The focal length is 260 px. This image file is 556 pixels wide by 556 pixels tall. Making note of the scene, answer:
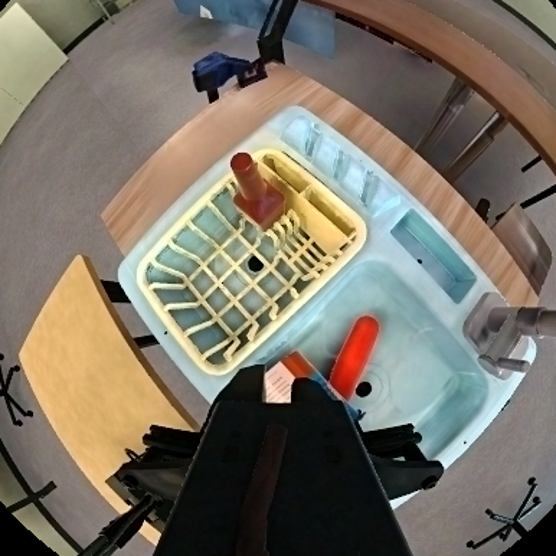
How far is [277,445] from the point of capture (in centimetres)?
3.4

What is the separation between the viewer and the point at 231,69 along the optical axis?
277 millimetres

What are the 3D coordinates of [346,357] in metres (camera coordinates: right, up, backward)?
(0.063, -0.075, -0.226)

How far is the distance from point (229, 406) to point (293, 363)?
0.17 m

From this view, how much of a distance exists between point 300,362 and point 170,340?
0.12 metres

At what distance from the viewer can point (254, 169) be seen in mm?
148

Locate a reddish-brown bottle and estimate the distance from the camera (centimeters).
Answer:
[268,211], 20.1 centimeters

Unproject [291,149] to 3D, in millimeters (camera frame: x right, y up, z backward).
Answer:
(13, 121, -220)

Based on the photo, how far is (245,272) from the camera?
0.27 metres

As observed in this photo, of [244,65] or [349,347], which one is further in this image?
[244,65]

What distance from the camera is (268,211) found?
20.1 centimetres

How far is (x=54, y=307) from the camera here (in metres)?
0.37

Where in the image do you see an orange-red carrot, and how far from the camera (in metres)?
(355,366), 0.221 metres

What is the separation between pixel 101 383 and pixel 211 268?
312mm

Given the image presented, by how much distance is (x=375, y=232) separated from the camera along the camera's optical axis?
8.05 inches

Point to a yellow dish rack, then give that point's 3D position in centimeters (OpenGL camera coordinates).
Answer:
[319,215], at (3.4, 5.1, -20.4)

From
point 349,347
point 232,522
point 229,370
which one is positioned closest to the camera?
point 232,522

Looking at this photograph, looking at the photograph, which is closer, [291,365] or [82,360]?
[291,365]

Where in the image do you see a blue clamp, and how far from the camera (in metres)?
(223, 65), 0.264 metres

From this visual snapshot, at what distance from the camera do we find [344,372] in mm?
223

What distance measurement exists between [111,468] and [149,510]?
0.834 feet
